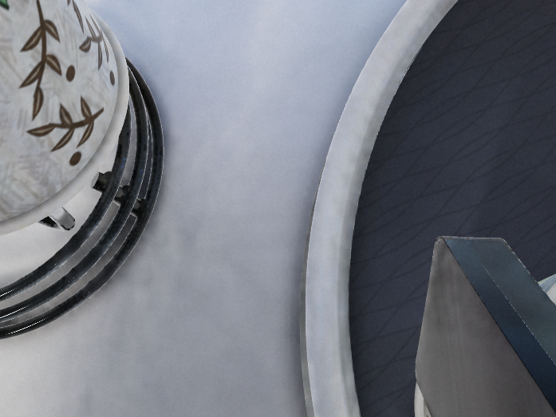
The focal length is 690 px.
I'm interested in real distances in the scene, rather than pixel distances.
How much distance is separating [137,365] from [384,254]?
0.111 meters

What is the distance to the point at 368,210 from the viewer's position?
277mm

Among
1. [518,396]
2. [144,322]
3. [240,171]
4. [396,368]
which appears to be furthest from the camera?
[240,171]

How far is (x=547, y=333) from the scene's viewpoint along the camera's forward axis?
2.48 inches

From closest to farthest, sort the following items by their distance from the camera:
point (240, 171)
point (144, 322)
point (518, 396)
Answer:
point (518, 396) < point (144, 322) < point (240, 171)

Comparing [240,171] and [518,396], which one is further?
[240,171]

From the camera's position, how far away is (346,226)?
272 mm

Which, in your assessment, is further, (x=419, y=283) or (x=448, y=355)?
(x=419, y=283)

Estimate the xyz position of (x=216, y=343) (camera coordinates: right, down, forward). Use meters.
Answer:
(-0.026, 0.056, 0.284)

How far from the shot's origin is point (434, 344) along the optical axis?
0.082 m

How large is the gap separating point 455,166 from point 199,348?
127mm

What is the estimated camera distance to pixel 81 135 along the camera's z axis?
7.21 inches

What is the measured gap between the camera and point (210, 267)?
0.296 m

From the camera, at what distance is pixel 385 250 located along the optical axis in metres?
0.271

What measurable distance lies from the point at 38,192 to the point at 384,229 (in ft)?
0.462

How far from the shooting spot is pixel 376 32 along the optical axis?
0.329 meters

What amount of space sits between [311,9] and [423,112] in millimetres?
85

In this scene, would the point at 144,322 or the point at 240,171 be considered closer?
the point at 144,322

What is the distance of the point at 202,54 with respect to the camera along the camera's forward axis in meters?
0.334

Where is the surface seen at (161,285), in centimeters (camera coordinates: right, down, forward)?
(-5.0, 3.3, 29.5)

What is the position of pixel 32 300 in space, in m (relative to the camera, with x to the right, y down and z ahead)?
(-0.101, 0.038, 0.278)

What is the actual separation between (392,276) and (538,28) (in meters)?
0.124

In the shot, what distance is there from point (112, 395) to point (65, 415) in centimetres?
2.1
